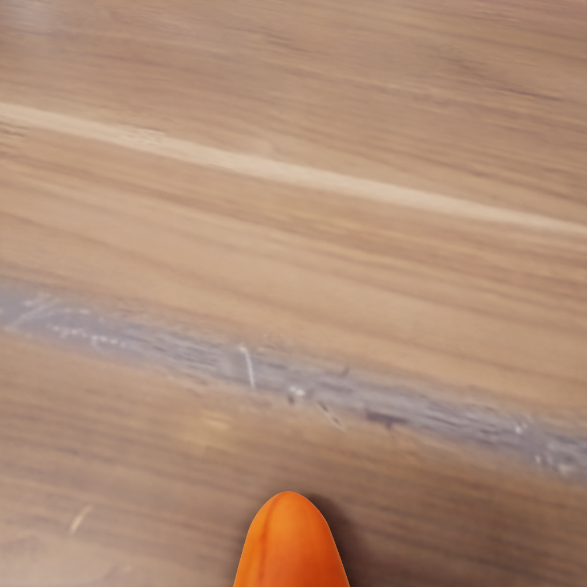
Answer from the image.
What's the depth to the spot at pixel (x=295, y=163)?
a. 5.7 centimeters
b. 12.6 centimeters
c. 2.6 centimeters
d. 27.5 centimeters
d
Roughly how far is the spot at pixel (x=559, y=32) from the spot at pixel (x=295, y=163) in the actual scene?
a. 35.8 centimeters
b. 17.1 centimeters
b
distance from camera to the spot at pixel (x=583, y=65)?
a. 128.3 centimeters
b. 31.0 centimeters
c. 63.0 centimeters
b
